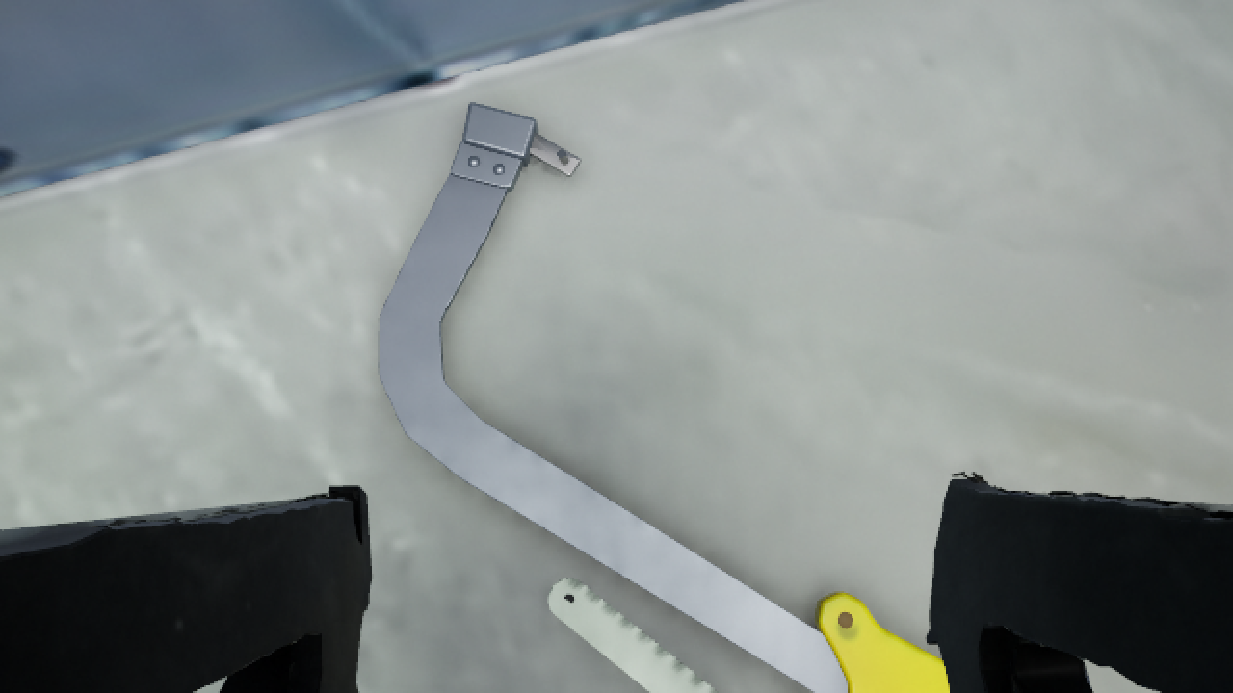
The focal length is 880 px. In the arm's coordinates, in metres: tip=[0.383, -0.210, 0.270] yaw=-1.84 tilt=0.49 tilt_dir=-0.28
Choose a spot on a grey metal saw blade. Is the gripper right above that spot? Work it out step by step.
Grey metal saw blade: pixel (644, 661)
Going straight down, the gripper lands at: (620, 536)
Error right in the image ≈ 0.007 m
Error up in the image ≈ -0.034 m
Image right, in the arm's axes = (cos(yaw), sin(yaw)) = (cos(-1.84), sin(-1.84)) = (-0.266, -0.964)
Image up, in the arm's axes = (-sin(yaw), cos(yaw)) = (0.964, -0.266)
Move = error right * image right + error up * image up = 0.007 * (-0.266, -0.964) + (-0.034) * (0.964, -0.266) = (-0.035, 0.002) m
New position = tip + move = (0.383, -0.210) + (-0.035, 0.002) = (0.348, -0.208) m
Distance to move = sqrt((-0.035)^2 + 0.002^2) = 0.035 m
Lined up (within 0.02 m)? 0.035 >= 0.02, so no
